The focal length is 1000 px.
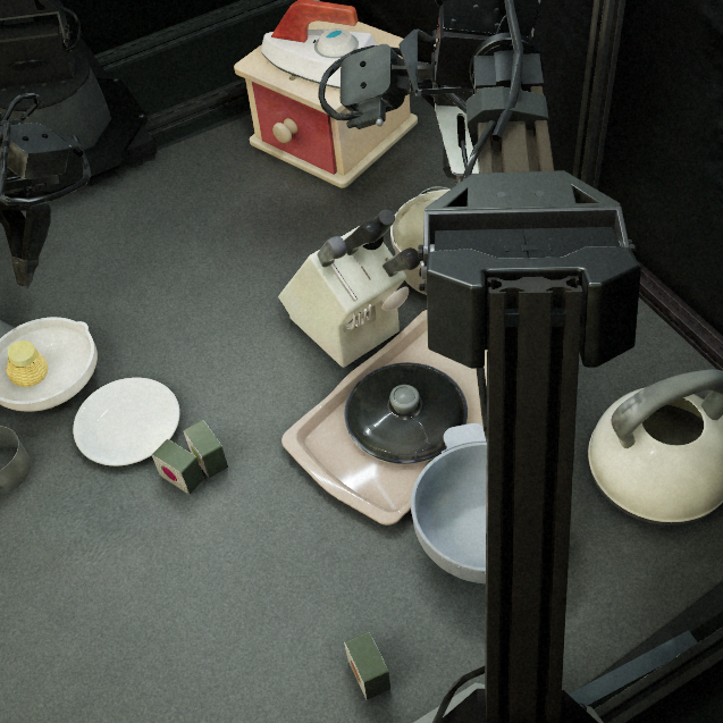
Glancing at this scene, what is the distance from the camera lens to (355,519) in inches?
34.64

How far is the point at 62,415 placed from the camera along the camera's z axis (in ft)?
3.194

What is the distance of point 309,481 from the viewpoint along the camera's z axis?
0.907 meters

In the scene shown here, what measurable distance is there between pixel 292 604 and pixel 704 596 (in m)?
0.338

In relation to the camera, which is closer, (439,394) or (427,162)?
(439,394)

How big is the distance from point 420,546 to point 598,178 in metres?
0.427

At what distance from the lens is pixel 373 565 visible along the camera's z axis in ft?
2.791

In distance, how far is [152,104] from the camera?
1279 millimetres

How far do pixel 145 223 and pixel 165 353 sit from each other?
200 mm

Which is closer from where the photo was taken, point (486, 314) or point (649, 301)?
point (486, 314)

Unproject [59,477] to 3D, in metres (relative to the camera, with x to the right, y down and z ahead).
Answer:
(-0.281, 0.108, 0.929)

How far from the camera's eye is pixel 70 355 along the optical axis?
1.014 m

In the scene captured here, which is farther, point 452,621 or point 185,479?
point 185,479

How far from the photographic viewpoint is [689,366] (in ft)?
3.148

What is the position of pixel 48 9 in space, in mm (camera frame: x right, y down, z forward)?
(-341, -384, 1085)

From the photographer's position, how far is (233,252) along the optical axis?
1.099 metres

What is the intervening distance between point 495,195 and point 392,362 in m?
0.475
